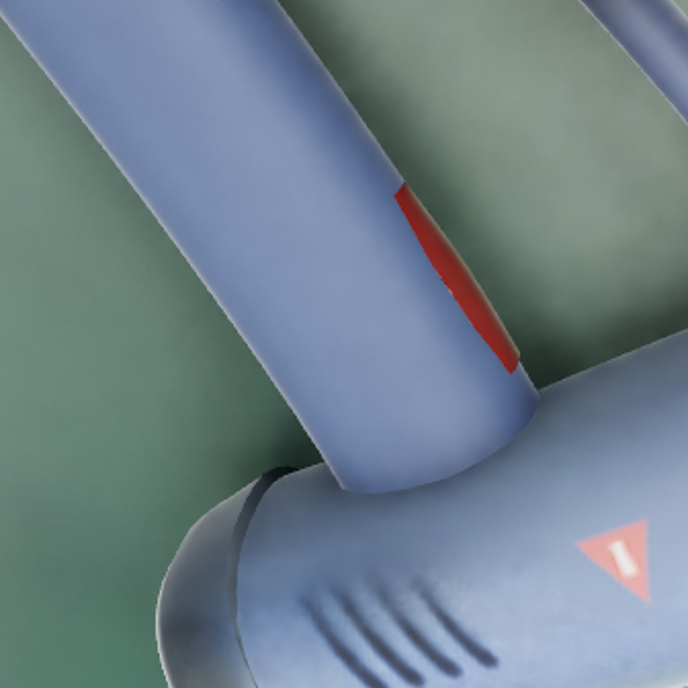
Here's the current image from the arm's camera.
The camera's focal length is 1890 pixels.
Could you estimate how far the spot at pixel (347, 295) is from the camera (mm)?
about 331mm
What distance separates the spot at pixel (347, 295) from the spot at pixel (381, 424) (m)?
about 0.025m
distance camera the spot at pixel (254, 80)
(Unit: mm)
about 324mm
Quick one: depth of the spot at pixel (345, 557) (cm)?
about 33.3cm
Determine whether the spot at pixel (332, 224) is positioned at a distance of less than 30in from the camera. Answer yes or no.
yes
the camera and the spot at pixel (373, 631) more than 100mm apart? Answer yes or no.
yes
